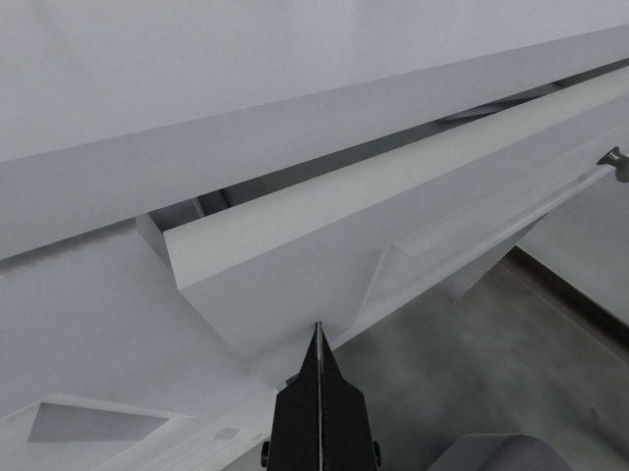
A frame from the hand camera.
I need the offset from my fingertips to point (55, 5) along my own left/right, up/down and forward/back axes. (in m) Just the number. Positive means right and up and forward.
-0.115, 0.124, 0.059
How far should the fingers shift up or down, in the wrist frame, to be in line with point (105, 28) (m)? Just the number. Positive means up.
0.106
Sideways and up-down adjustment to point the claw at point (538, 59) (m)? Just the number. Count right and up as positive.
0.070, 0.096
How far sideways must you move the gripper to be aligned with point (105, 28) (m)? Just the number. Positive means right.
-0.070
